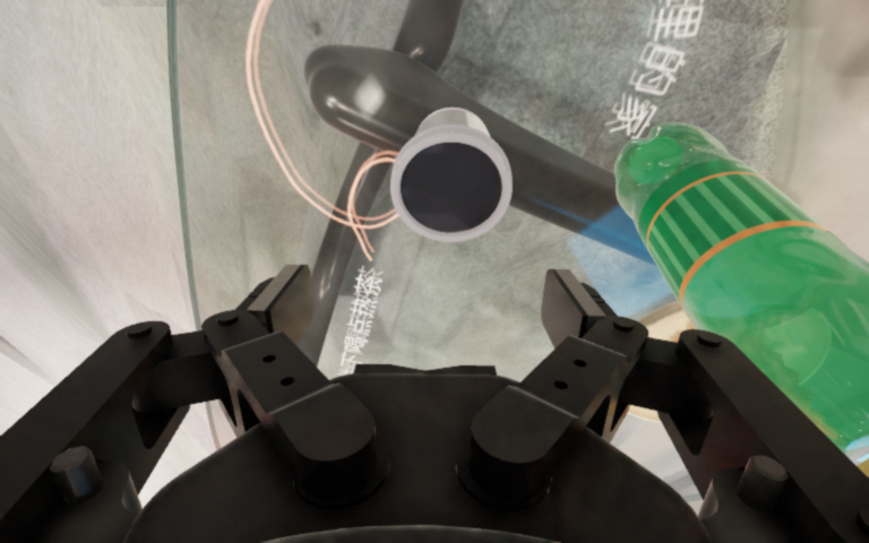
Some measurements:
Input: What is the depth gap between the gripper fingertips and the spot at pixel (431, 147), along the approach direction only? No need to be exact.
Output: 3 inches
Input: I need the distance between the fingertips and the spot at pixel (694, 253). No need to be exact.
Output: 5 inches
Input: What's the distance from my viewpoint to the spot at pixel (783, 224)? No need to be exact.
Output: 7 inches
